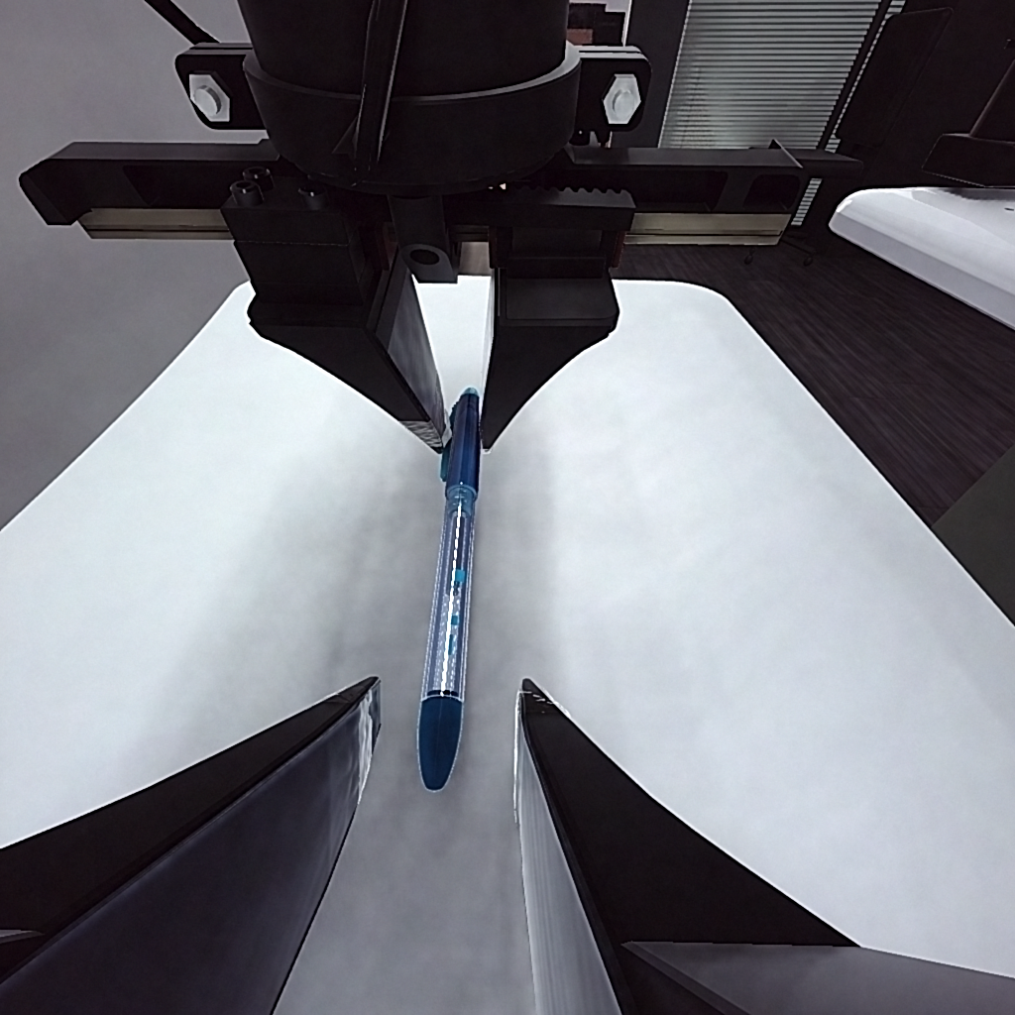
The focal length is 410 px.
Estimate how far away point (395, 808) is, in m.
0.119
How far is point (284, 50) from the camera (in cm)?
6.2
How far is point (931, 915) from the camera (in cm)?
10.6
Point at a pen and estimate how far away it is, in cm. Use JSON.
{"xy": [452, 637], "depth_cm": 10.6}
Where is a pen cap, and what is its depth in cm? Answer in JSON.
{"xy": [456, 458], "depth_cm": 15.0}
